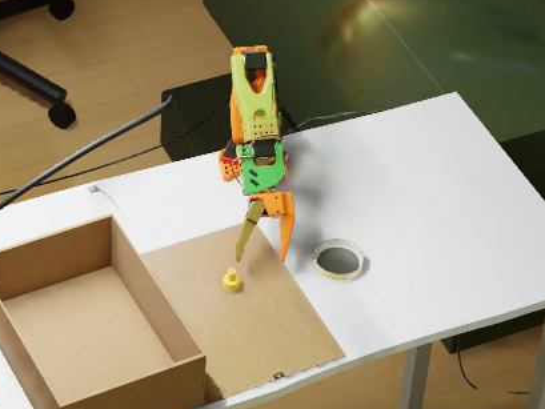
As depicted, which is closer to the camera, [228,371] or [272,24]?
[228,371]

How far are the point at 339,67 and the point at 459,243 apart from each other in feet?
3.329

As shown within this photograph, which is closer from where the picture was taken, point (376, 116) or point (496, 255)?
point (496, 255)

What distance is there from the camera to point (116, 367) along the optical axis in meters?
2.910

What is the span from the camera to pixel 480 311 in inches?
119.36

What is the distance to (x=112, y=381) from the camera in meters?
2.891

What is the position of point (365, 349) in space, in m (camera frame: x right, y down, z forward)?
(0.133, 0.207, 2.964)

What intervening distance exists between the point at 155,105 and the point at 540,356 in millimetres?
1440

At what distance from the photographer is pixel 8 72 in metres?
4.337

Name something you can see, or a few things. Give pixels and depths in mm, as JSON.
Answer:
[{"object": "empty brown cardboard box", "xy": [168, 339], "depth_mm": 2913}, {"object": "round tin jar lid", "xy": [347, 257], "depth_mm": 3093}]

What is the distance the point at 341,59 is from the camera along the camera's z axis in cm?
405.6

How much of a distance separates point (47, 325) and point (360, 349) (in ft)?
1.471

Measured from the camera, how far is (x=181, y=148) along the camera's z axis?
4.197 meters

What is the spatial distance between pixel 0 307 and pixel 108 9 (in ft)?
6.252

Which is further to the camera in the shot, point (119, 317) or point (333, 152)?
point (333, 152)

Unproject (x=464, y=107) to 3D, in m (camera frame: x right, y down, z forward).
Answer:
(0.310, -0.157, 3.357)

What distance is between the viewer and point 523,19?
3852 mm

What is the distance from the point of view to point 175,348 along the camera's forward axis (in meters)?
2.899
